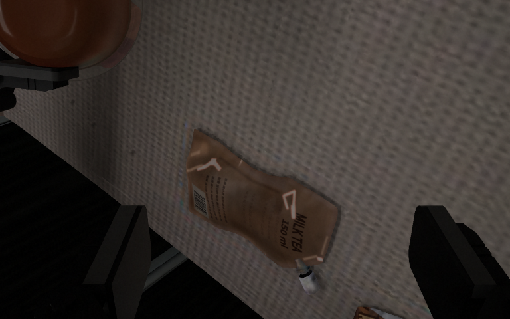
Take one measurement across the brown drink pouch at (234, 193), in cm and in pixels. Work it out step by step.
Real span ≈ 17.9 cm
Opposite edges: (185, 164), (327, 247)
Span in the image = sqrt((327 - 185)^2 + (247 - 164)^2) = 164 px
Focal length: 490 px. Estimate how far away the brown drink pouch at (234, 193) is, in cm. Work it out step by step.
Depth = focal length * real span / span in the image = 490 * 17.9 / 164 = 53.5 cm
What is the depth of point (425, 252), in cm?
13.6
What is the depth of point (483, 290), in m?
0.11
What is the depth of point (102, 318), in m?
0.10
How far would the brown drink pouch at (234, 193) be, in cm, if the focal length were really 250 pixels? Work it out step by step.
Depth = focal length * real span / span in the image = 250 * 17.9 / 164 = 27.3 cm
